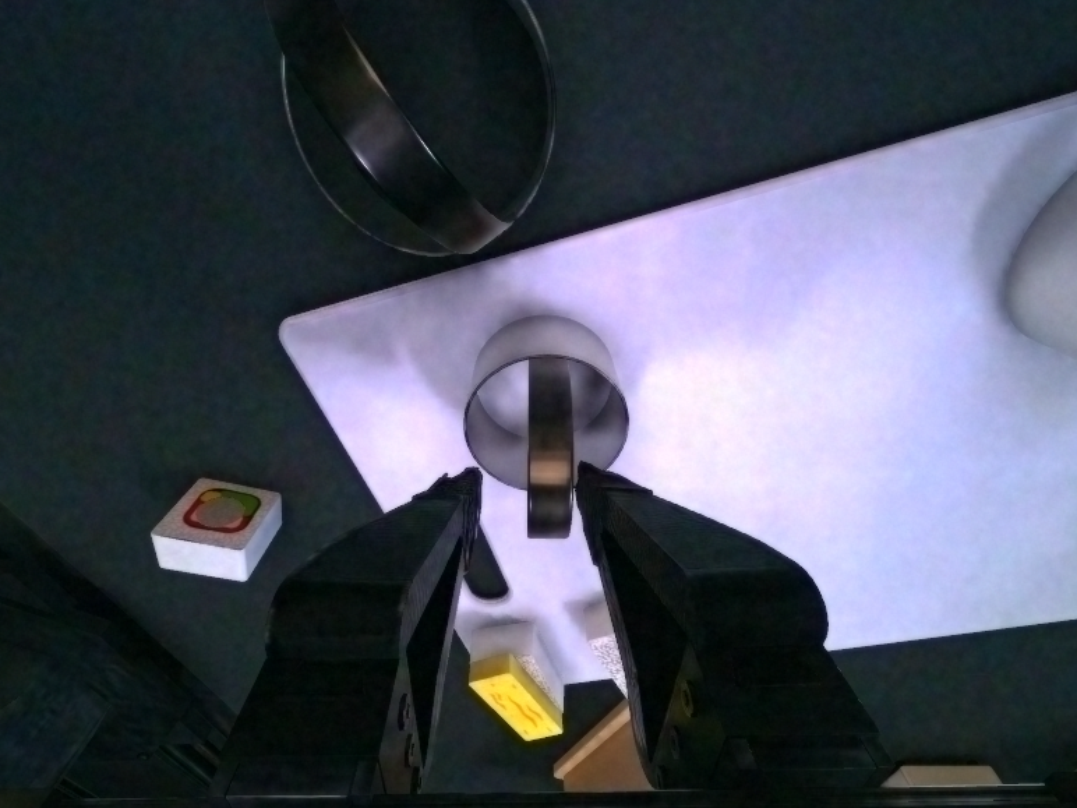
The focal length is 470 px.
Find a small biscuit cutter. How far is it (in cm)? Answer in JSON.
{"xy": [554, 443], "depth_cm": 12.1}
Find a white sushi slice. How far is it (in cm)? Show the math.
Pixel: (186, 537)
Opposite edges: (206, 576), (225, 481)
Size in pixels = √((225 − 206)² + (576 − 481)²) = 97 px
True size ≈ 4.3 cm
Distance = focal length × true size / size in pixels = 470 × 4.3 / 97 = 20.8 cm
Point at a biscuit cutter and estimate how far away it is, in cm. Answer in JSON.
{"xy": [335, 113], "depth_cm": 7.7}
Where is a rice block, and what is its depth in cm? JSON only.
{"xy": [521, 645], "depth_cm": 26.2}
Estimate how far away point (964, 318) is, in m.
0.168
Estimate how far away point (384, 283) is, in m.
0.170
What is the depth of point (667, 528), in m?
0.090
